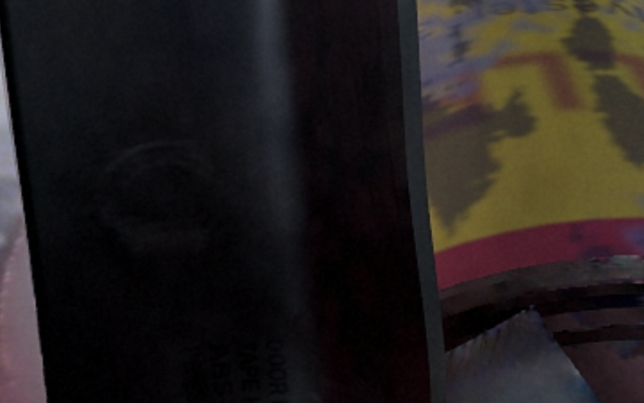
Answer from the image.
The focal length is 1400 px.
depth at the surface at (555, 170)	24 centimetres.
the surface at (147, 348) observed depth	14 centimetres.
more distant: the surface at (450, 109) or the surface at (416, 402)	The surface at (450, 109).
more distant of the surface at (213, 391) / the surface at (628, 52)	The surface at (628, 52).
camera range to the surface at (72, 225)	12 centimetres.
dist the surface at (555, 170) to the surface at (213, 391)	11 centimetres.
